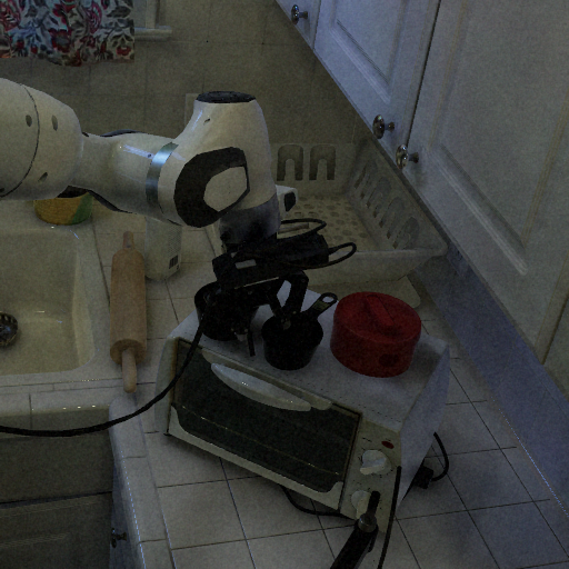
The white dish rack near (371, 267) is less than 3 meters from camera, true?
yes
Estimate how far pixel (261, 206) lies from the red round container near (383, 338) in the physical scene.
~0.27 meters
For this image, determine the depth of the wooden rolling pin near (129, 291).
~1.66 meters
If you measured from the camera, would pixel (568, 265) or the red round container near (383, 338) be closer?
pixel (568, 265)
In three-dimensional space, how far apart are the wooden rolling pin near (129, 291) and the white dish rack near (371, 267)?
~0.44 meters
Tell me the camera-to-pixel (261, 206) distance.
~1.17 meters
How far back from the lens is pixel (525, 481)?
~1.49 meters
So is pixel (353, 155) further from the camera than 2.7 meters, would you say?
no
